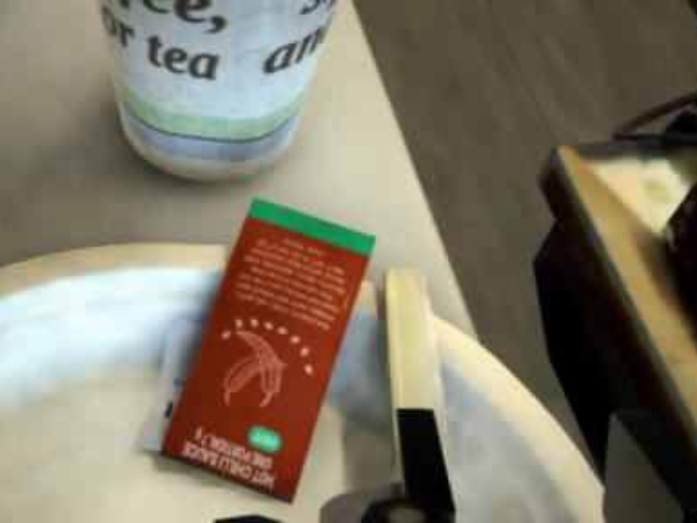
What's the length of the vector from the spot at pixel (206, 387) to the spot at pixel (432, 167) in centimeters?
Approx. 130.4 cm
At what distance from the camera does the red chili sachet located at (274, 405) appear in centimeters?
Approx. 23.8 cm
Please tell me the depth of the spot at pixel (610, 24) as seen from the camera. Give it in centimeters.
Approx. 183.0 cm
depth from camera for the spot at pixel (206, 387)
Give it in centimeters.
Approx. 23.8 cm
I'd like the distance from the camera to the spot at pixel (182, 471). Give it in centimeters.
Approx. 23.6 cm
